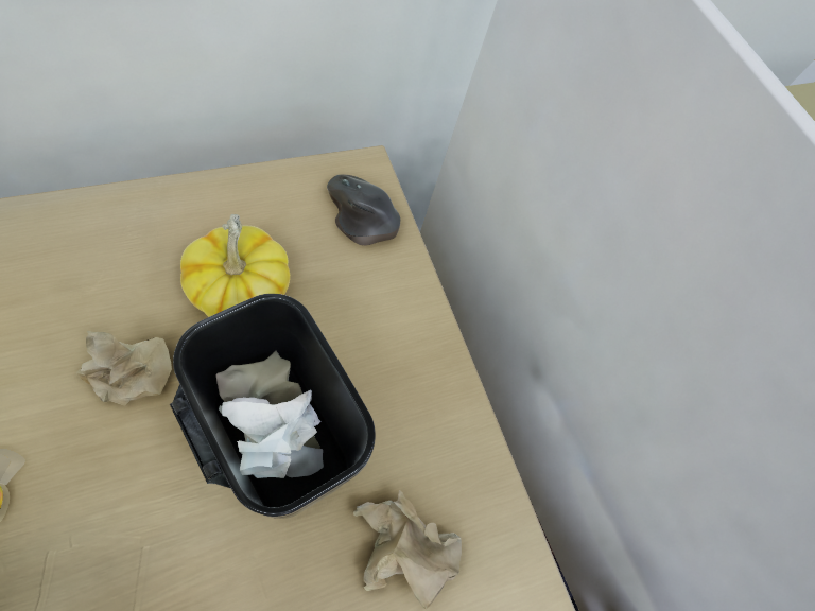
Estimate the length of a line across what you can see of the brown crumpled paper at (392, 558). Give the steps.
Real size ≈ 9.1 cm
Opposite edges: (368, 590), (422, 521)
Size in pixels = sqrt((422 - 368)^2 + (590 - 521)^2) = 88 px
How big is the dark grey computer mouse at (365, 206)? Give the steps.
Real size ≈ 8.0 cm
Opposite edges: (337, 214), (391, 200)
Size in pixels = sqrt((391 - 337)^2 + (214 - 200)^2) = 56 px
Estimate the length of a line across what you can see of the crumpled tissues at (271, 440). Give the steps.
Real size ≈ 7.6 cm
Opposite edges: (268, 401), (275, 477)
Size in pixels = sqrt((275 - 268)^2 + (477 - 401)^2) = 76 px
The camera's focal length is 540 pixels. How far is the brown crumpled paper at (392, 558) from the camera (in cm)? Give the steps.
Depth = focal length * real size / size in pixels = 540 * 9.1 / 88 = 55.8 cm
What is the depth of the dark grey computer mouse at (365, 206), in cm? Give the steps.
Depth = focal length * real size / size in pixels = 540 * 8.0 / 56 = 77.1 cm
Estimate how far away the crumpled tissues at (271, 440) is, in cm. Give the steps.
Depth = focal length * real size / size in pixels = 540 * 7.6 / 76 = 54.0 cm
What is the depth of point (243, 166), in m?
0.788
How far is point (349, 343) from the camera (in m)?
0.691
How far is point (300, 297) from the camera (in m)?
0.709
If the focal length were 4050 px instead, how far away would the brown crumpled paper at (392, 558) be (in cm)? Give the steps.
Depth = focal length * real size / size in pixels = 4050 * 9.1 / 88 = 418.8 cm
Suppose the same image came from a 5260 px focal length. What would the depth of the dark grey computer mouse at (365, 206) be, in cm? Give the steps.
Depth = focal length * real size / size in pixels = 5260 * 8.0 / 56 = 751.4 cm
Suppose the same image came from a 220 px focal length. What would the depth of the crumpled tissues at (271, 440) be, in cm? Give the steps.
Depth = focal length * real size / size in pixels = 220 * 7.6 / 76 = 22.0 cm
